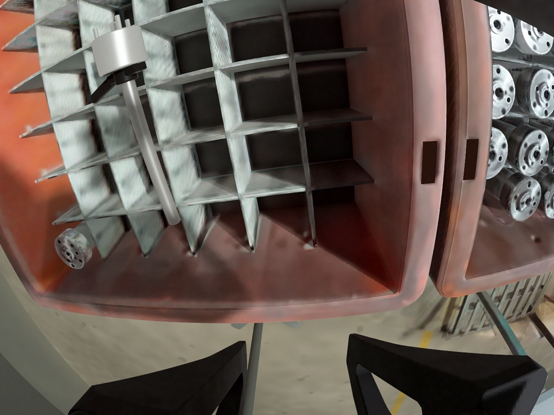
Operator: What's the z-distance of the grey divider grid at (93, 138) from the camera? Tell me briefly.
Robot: It's roughly 22.1 centimeters from the lens.
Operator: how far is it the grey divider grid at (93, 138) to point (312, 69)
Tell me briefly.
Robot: About 20.4 centimeters, straight-line.
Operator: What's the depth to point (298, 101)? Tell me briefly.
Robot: I'd say 16.4 centimeters.
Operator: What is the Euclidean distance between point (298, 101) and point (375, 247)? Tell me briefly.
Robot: The distance is about 11.5 centimeters.
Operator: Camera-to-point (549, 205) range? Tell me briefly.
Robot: About 15.8 centimeters.
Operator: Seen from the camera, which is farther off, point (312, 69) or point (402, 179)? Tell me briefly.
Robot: Point (312, 69) is the more distant one.
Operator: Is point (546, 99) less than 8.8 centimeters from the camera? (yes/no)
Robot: no
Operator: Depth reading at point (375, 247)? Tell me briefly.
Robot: Point (375, 247) sits about 19.8 centimeters away.
